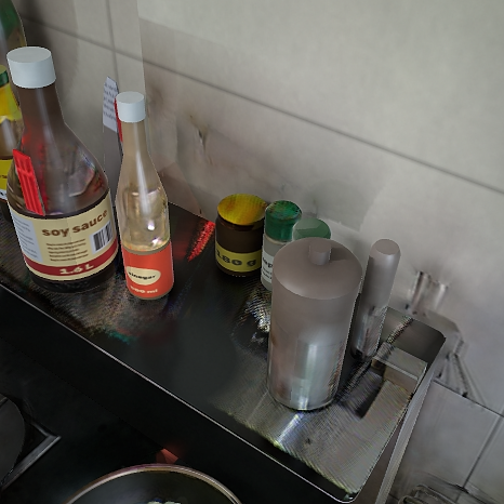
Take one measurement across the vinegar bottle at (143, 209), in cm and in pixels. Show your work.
Actual span ≈ 5.3 cm
Opposite edges: (117, 213), (167, 206)
Apparent span = sqrt((167 - 117)^2 + (213 - 206)^2) = 50 px
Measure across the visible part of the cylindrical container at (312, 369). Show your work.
Actual span ≈ 7.5 cm
Opposite edges: (270, 321), (350, 325)
Apparent span = sqrt((350 - 270)^2 + (325 - 321)^2) = 80 px
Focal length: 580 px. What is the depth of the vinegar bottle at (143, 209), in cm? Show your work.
Distance = focal length * actual span / apparent span = 580 * 5.3 / 50 = 61.5 cm
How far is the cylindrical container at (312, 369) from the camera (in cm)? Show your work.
Distance = focal length * actual span / apparent span = 580 * 7.5 / 80 = 54.4 cm
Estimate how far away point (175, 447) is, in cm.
104.5
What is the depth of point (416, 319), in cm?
71.0
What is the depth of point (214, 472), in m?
1.01
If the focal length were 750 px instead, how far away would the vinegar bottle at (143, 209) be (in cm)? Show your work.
Distance = focal length * actual span / apparent span = 750 * 5.3 / 50 = 79.5 cm
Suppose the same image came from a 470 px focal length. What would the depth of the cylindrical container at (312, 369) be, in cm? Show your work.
Distance = focal length * actual span / apparent span = 470 * 7.5 / 80 = 44.1 cm
